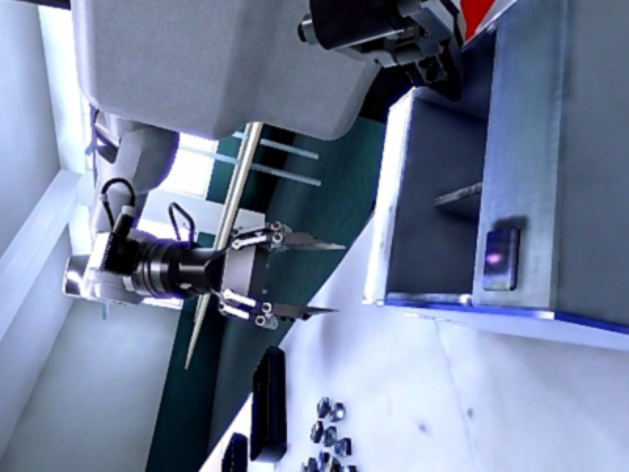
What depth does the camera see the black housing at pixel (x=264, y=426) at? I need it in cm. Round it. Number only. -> 78
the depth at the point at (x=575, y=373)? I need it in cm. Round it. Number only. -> 25
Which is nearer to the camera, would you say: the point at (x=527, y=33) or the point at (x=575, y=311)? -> point at (x=575, y=311)
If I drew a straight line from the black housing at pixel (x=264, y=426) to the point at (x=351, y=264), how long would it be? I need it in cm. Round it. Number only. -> 43
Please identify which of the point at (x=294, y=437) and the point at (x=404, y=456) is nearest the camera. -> point at (x=404, y=456)
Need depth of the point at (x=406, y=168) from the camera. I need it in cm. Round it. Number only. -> 22
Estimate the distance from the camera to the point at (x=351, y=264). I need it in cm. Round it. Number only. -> 60
